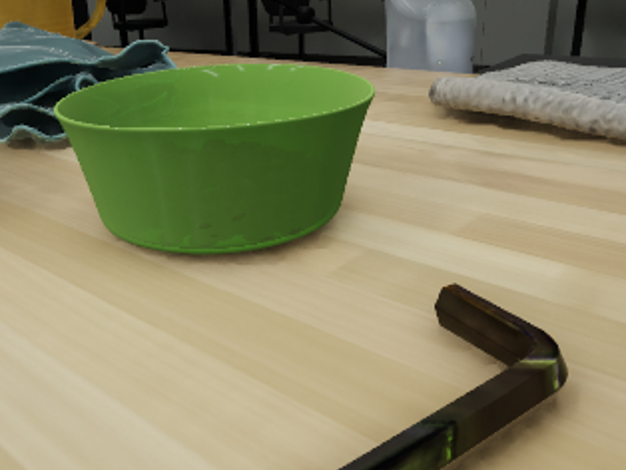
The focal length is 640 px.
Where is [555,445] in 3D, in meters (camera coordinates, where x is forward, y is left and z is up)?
(0.138, -0.048, -0.042)

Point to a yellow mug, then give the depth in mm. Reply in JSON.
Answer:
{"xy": [24, 0], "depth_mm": 608}

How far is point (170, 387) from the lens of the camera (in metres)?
0.154

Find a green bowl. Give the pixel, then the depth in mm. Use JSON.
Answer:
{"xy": [304, 124], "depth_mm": 195}

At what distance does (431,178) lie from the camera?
0.294 m

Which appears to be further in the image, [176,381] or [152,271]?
[152,271]

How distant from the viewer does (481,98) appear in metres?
0.371

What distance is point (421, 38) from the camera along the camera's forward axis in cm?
78.8

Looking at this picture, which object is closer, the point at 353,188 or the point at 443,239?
the point at 443,239

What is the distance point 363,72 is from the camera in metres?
0.561

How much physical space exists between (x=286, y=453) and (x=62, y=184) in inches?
8.27

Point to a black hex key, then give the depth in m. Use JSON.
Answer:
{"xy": [425, 445], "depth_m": 0.121}

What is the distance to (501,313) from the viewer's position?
6.38 inches

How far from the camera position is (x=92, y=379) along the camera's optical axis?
15.6 cm

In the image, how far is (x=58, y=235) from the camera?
0.239 m

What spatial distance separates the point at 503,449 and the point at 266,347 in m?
0.062

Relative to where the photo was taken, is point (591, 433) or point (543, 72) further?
point (543, 72)

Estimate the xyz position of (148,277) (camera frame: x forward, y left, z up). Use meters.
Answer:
(0.206, 0.054, -0.014)

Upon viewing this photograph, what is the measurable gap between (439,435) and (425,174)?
189 mm
